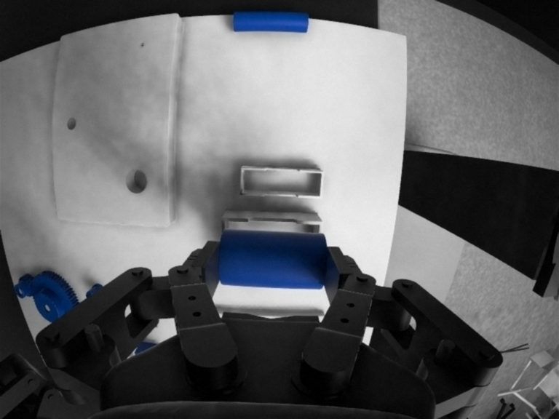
1. quick check: the surface at (480,93) or the surface at (354,36) closer to cam?
surface at (354,36)
2. How far away does the surface at (448,92) sit from the point where this was shot? Report lengths in mm. Digits only.
1010
3. distance the surface at (102,276) and the thick blue cylinder at (295,269)
Report lengths in mm. Digits only.
174
4. Can you tell how far the small blue gear at (22,282) is from the camera? Report lengths in mm. Digits only.
189
5. Guess how far the thin blue cylinder at (247,22) is from the lens. Report lengths in mm. Digits only.
154
